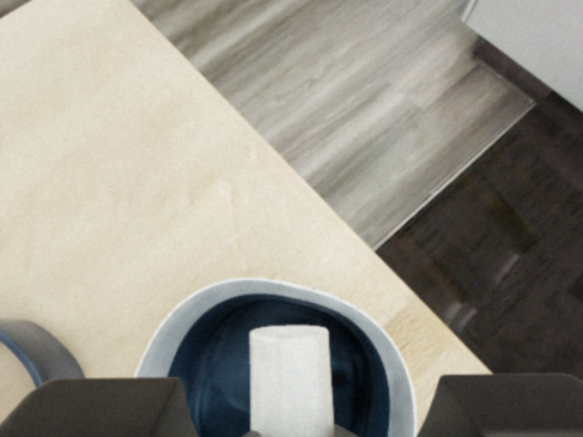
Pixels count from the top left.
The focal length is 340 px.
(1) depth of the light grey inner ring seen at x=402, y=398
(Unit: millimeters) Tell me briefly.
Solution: About 163 millimeters.
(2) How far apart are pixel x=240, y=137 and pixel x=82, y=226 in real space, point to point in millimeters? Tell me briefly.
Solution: Roughly 158 millimeters.
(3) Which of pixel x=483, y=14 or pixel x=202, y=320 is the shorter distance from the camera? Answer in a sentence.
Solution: Pixel x=202, y=320 is closer.
